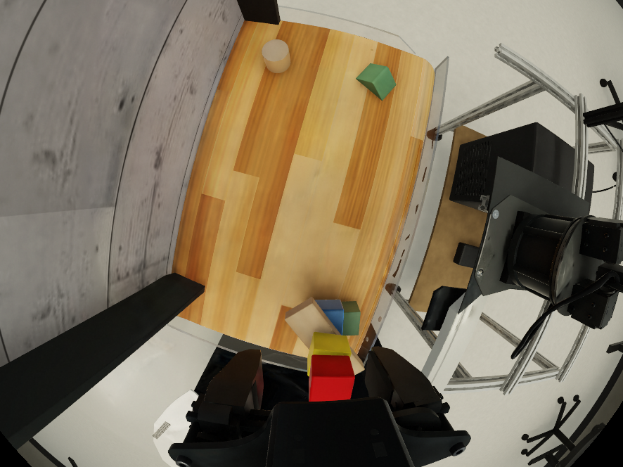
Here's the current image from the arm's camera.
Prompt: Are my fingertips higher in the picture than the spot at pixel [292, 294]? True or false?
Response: False.

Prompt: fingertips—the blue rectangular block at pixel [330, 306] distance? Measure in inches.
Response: The gap is 4.7 inches.

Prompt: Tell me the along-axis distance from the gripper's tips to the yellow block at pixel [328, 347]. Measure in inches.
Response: 2.7 inches from the fingertips.

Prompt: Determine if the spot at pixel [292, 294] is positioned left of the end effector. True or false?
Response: True

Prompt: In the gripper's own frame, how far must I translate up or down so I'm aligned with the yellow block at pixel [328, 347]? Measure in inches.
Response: The up/down move of the end effector in its own frame that lines it up with the yellow block at pixel [328, 347] is 1.3 inches down.

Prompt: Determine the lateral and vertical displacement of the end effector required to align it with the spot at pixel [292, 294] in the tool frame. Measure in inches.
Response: Aligning the claw with the spot at pixel [292, 294] in gripper coordinates takes 0.7 inches to the left and 1.0 inches down.

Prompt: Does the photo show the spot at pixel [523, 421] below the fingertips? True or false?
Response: True.

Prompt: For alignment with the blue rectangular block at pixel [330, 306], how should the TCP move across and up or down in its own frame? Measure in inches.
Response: Aligning the claw with the blue rectangular block at pixel [330, 306] in the tool frame takes 0.8 inches to the right and 0.7 inches down.

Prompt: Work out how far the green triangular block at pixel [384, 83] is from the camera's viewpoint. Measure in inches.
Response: Close to 10.2 inches.

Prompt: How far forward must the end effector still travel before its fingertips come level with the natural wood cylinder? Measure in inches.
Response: Around 5.3 inches to go.

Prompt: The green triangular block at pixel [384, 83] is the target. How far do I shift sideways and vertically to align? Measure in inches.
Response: Move 3.3 inches to the right and 8.2 inches up to align with the green triangular block at pixel [384, 83].

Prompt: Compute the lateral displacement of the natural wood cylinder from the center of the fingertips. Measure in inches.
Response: Looks like 1.2 inches to the left.

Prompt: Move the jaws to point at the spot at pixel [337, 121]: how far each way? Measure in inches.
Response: Approximately 1.3 inches to the right and 6.5 inches up.

